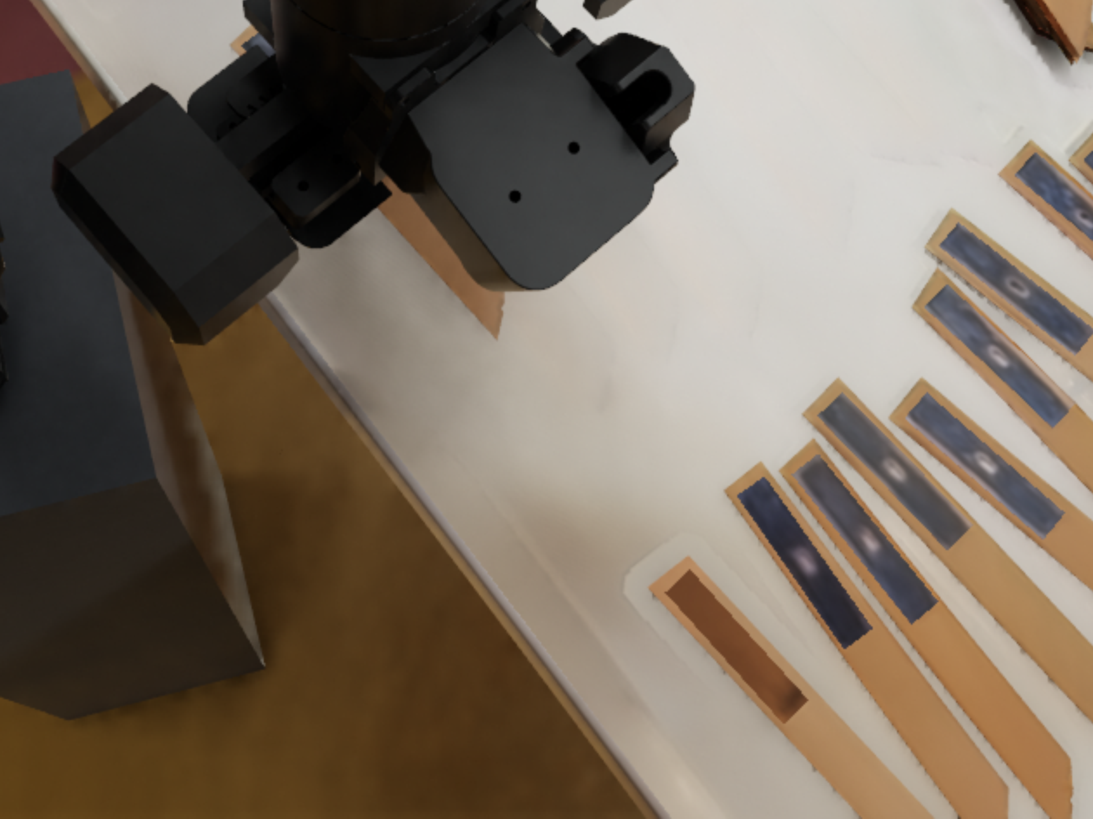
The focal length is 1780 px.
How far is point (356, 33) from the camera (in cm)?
41.3
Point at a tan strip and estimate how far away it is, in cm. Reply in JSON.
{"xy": [927, 623], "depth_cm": 53.2}
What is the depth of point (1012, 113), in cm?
59.0
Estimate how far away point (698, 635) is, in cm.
53.0
